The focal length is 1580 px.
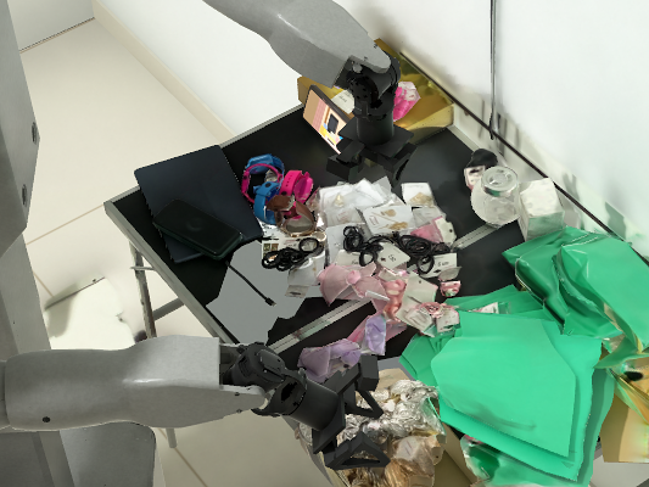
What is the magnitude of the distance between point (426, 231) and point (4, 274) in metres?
0.74

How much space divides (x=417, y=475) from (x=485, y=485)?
0.10m

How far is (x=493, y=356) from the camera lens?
2.39m

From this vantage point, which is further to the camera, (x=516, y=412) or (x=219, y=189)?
(x=219, y=189)

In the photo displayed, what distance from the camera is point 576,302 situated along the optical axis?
97.75 inches

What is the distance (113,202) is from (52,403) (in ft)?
2.54

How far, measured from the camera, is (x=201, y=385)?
2017mm

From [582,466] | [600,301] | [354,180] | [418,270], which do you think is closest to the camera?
[582,466]

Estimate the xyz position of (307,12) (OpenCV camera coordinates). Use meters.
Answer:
(-0.026, -0.345, 2.368)

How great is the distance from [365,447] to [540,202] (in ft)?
2.31

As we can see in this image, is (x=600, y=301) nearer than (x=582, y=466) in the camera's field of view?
No

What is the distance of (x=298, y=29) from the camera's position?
2.35m

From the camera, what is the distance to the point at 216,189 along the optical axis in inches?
108.03

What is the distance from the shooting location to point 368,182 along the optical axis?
106.40 inches

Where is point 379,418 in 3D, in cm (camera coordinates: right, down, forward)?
(7.9, 25.2, 227.8)

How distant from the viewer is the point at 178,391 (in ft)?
6.63

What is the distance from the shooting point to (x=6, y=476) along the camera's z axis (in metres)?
2.58
